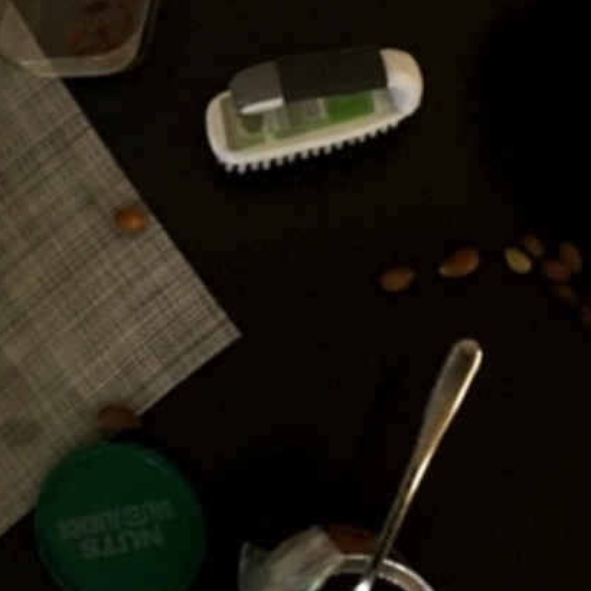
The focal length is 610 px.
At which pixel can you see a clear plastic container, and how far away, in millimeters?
(35, 48), 318 millimeters

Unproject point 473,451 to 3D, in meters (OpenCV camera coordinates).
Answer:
(0.090, 0.079, 0.296)

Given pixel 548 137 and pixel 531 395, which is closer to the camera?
pixel 531 395

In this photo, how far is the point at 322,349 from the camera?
30.2 centimetres

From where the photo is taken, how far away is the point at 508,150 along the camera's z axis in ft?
1.07

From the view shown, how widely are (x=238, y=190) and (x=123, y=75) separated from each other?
0.320 feet

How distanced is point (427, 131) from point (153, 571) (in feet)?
0.88

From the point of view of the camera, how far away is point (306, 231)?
1.022ft

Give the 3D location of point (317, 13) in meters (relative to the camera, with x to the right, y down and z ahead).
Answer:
(0.008, -0.164, 0.334)

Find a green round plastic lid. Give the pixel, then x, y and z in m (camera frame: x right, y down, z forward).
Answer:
(140, 558), at (-0.079, 0.124, 0.274)

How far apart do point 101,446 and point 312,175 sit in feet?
0.56

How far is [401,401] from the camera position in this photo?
0.30 meters

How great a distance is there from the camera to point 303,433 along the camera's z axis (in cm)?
29.4

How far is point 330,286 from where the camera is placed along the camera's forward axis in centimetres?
30.7

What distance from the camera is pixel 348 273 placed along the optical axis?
12.16 inches

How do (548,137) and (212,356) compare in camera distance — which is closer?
(212,356)

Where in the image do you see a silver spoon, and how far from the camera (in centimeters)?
(446,392), 23.0 centimeters

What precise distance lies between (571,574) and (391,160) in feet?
0.81

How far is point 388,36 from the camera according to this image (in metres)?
0.33
